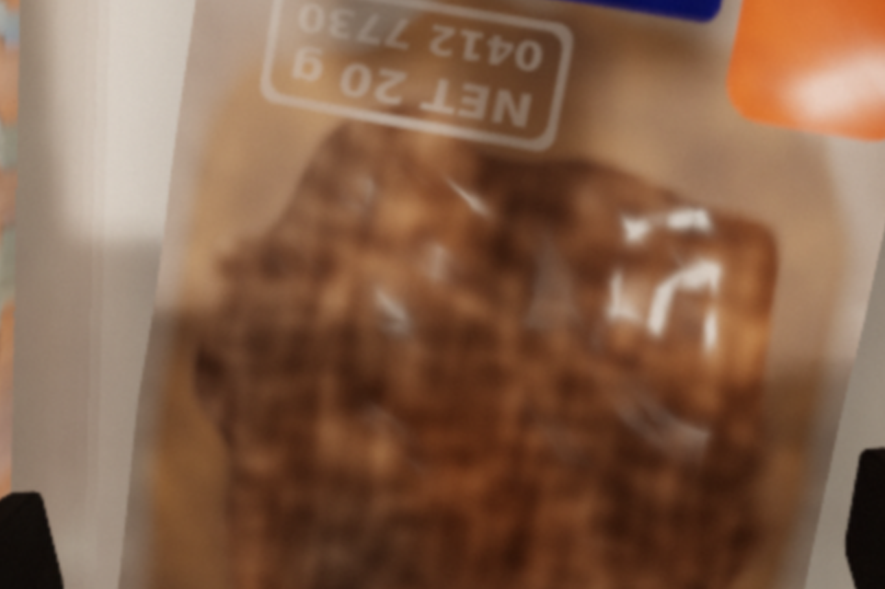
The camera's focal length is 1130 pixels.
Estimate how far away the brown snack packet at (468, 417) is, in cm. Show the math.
True size ~ 8.0 cm
Edge pixels: (145, 366), (827, 474)
Size in pixels = sqrt((827 - 145)**2 + (474 - 366)**2) = 690 px
Depth = focal length * true size / size in pixels = 1130 * 8.0 / 690 = 13.1 cm
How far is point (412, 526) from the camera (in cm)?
12.9
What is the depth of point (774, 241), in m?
0.12
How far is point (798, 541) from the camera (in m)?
0.13
